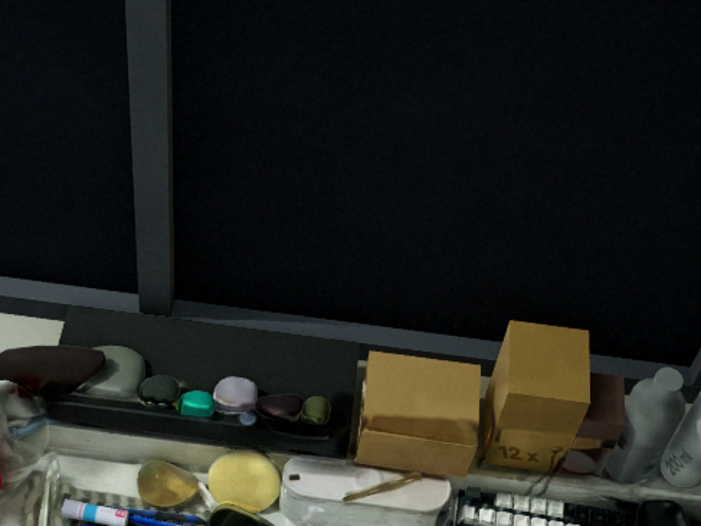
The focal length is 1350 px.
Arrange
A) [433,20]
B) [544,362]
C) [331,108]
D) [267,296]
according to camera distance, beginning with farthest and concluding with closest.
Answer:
1. [267,296]
2. [544,362]
3. [331,108]
4. [433,20]

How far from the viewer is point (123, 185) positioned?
1.38 metres

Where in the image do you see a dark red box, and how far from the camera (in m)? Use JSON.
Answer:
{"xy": [583, 458], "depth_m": 1.455}

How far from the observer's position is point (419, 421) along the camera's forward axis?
1425 millimetres

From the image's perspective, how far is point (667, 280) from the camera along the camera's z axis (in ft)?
4.67

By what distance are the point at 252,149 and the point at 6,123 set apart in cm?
24.3

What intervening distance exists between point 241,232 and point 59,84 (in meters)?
0.26

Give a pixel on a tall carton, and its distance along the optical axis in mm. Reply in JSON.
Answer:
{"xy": [553, 397], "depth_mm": 1370}

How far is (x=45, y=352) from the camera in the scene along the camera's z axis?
1.41 metres

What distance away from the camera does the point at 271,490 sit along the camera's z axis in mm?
1468

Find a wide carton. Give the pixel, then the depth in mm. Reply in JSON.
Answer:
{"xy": [426, 427], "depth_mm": 1421}

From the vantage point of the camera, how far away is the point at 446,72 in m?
1.22

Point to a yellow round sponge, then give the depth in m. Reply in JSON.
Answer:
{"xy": [232, 484], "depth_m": 1.466}

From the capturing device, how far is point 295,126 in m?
1.29

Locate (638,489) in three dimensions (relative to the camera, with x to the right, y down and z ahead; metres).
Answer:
(0.315, 0.248, 1.482)

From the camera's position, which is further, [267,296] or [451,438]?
[267,296]

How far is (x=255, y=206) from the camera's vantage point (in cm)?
139.2

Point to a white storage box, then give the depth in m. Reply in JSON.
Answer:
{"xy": [422, 512], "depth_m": 1.441}

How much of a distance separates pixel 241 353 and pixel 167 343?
0.265 ft

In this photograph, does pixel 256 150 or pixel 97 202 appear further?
pixel 97 202

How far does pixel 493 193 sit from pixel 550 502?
0.37 m

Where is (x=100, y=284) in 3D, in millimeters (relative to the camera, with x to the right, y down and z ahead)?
(-282, 24, 1524)
